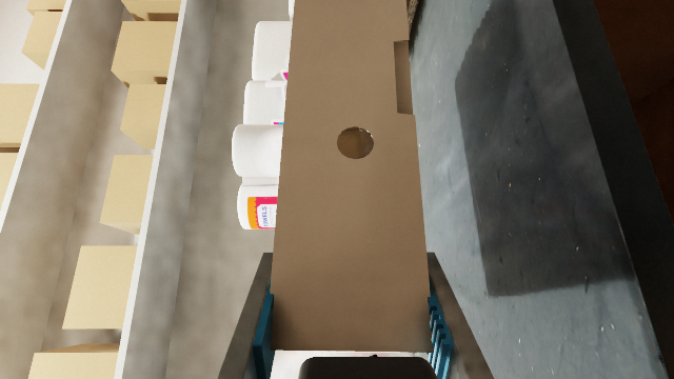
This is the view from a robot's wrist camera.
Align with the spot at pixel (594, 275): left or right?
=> right
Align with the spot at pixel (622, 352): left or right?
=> right
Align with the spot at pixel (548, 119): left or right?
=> right
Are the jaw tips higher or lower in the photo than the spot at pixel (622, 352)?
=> higher
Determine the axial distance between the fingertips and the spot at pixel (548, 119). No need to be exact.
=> 5 in
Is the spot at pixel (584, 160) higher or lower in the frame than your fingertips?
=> higher
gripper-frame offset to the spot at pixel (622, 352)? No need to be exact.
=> right by 6 in, then down by 3 in, then forward by 1 in
